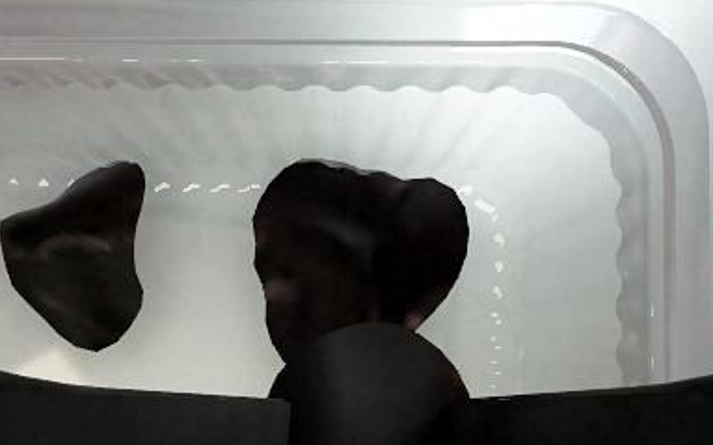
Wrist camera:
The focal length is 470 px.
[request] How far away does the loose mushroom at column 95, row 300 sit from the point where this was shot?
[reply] Approximately 10.0 cm.
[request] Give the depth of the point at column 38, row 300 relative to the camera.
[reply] Close to 9.7 cm.
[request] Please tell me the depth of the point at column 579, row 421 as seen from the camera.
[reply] 3.2 cm from the camera.
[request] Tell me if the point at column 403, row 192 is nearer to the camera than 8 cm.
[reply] No.
